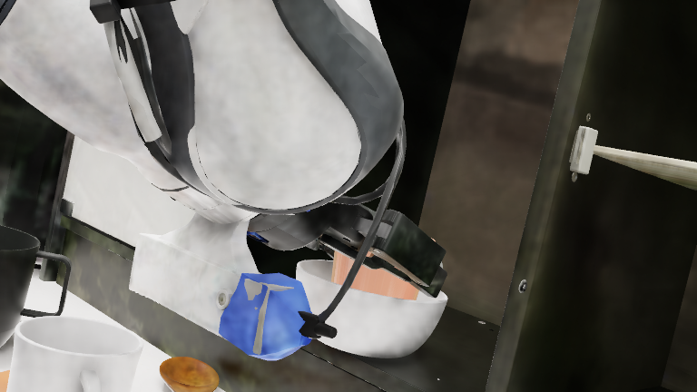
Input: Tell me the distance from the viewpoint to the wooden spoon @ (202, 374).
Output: 651mm
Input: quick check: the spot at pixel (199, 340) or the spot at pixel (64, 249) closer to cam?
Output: The spot at pixel (199, 340)
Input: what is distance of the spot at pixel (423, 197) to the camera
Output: 858mm
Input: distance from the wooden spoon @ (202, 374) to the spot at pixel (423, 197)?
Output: 328mm
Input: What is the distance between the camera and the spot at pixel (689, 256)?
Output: 647mm
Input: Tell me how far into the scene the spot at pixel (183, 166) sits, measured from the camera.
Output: 299mm
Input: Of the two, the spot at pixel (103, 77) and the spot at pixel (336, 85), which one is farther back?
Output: The spot at pixel (103, 77)
